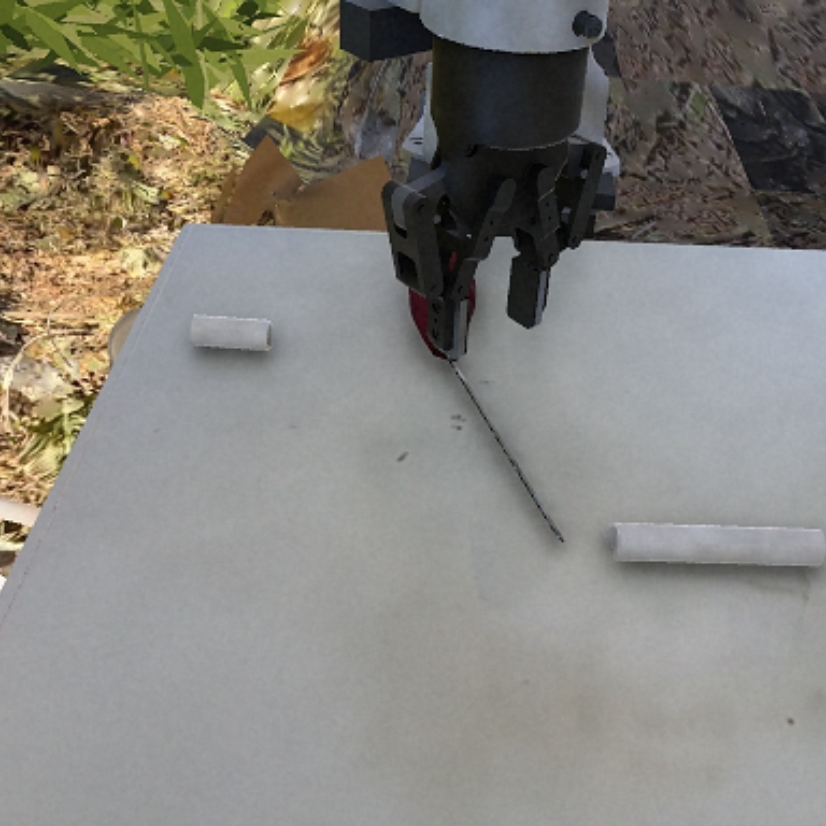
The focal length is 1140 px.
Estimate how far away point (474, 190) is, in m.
0.56
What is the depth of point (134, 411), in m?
0.67
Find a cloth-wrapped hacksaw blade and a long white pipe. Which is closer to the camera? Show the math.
Cloth-wrapped hacksaw blade: pixel (422, 306), depth ≈ 74.3 cm
Long white pipe: pixel (807, 547), depth ≈ 58.5 cm
Compare the depths: 58.5 < 74.3
Closer: long white pipe
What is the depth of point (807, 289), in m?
0.84
